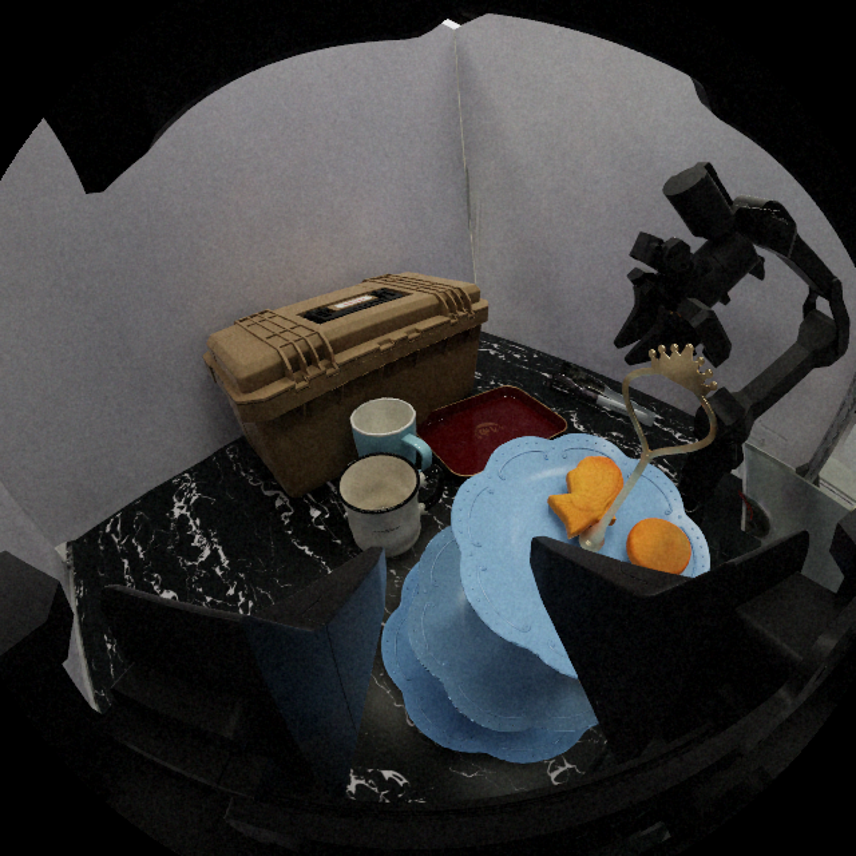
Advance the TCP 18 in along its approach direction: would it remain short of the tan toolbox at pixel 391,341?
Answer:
no
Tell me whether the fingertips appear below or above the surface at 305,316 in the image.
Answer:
below
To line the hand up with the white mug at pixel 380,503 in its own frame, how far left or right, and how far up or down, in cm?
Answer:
left 6.4 cm, down 10.0 cm
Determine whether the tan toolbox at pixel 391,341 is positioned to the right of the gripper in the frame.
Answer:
no
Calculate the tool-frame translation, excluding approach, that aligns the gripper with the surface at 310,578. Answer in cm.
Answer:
left 14.2 cm, down 16.8 cm
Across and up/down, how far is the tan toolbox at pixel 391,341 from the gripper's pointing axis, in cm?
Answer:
left 4.9 cm, up 11.1 cm
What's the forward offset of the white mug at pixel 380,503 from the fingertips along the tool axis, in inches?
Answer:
12.9 in
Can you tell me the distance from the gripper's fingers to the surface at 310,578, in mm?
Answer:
327 mm
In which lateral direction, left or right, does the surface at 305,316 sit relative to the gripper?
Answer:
left
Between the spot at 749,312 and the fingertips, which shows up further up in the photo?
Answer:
the spot at 749,312
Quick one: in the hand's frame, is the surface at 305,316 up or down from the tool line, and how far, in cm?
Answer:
up 15.5 cm
